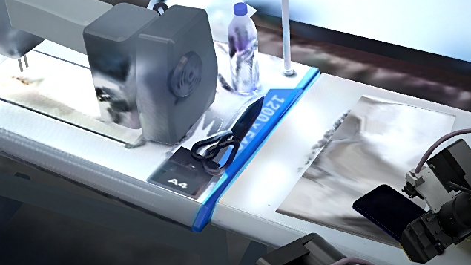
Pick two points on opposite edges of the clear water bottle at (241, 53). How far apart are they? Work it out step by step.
True size ≈ 6.6 cm
Opposite edges: (229, 54), (258, 52)
Size in the image = √((258 - 229)² + (54 - 52)²) = 29 px
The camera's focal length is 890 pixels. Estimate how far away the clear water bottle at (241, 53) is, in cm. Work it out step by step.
Depth = focal length · true size / size in the image = 890 · 6.6 / 29 = 202.6 cm
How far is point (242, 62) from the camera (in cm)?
200.5
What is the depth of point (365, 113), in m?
1.969
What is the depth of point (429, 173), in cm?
146.6
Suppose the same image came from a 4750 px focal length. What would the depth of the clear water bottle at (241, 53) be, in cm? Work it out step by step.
Depth = focal length · true size / size in the image = 4750 · 6.6 / 29 = 1081.0 cm
